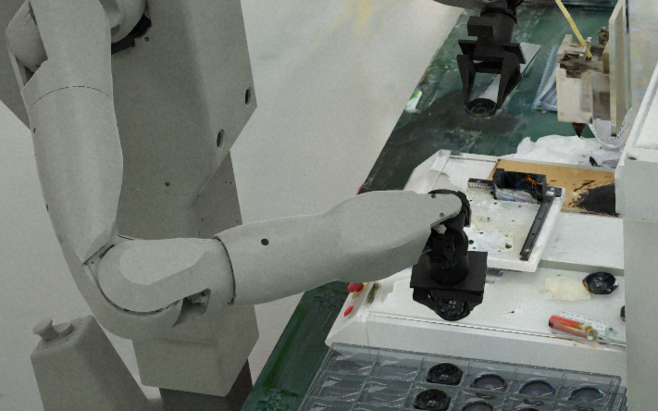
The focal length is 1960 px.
farther from camera (point column 383, row 207 vs point column 512, row 59): Point column 512, row 59.
point column 479, row 259 camera depth: 2.74 m.
point column 153, row 93 camera distance: 2.87 m.
point column 201, row 311 vs point column 96, row 357 nearer: Point column 201, row 311.
depth reading for point column 195, row 20: 2.79 m.
measured distance point column 479, row 259 to point column 201, row 311: 0.44 m.
